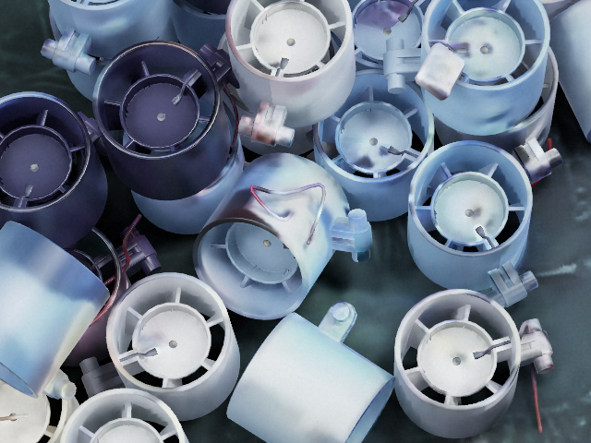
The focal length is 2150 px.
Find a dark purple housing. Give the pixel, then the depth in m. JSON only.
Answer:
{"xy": [154, 108], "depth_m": 0.959}

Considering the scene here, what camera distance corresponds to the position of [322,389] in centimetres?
94.9

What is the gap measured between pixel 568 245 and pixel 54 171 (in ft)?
0.818

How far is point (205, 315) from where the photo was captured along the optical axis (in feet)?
3.351

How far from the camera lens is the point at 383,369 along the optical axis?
39.73 inches

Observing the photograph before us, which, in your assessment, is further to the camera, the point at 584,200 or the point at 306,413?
the point at 584,200

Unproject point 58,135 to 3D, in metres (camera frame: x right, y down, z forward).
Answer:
(-0.104, -0.038, 0.949)

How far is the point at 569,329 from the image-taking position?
1011 mm

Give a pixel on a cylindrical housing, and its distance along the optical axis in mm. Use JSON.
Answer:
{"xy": [31, 290], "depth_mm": 913}

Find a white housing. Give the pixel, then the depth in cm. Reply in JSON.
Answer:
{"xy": [157, 327], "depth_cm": 98.5}

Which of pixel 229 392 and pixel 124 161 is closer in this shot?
pixel 124 161

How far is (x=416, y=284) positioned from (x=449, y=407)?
0.092 metres

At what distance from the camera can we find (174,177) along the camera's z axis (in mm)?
953

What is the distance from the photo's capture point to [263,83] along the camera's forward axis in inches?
37.17

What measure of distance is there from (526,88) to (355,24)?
0.115 metres

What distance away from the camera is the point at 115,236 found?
3.397 ft

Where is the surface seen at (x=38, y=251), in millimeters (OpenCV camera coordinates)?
(-110, 13, 918)

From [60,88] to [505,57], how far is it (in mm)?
233

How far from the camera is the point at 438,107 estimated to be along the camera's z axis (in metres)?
0.974
